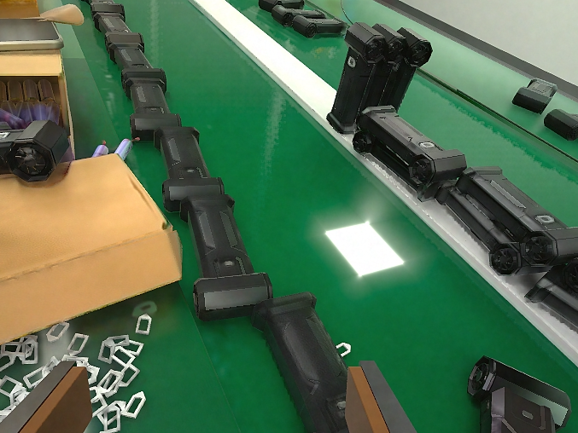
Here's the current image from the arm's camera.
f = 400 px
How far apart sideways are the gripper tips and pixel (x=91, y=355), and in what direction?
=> left by 12.2 centimetres
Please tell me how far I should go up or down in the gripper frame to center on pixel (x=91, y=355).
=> down by 10.4 centimetres
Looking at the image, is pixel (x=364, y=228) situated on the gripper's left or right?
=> right
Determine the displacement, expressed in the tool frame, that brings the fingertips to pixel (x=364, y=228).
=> right by 14.5 centimetres, down by 5.4 centimetres and forward by 42.0 centimetres
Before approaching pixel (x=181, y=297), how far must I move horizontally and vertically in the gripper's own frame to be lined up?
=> left by 6.3 centimetres and down by 8.2 centimetres
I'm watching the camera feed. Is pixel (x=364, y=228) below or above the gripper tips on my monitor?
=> above
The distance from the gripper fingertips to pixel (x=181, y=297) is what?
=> 27.6 centimetres
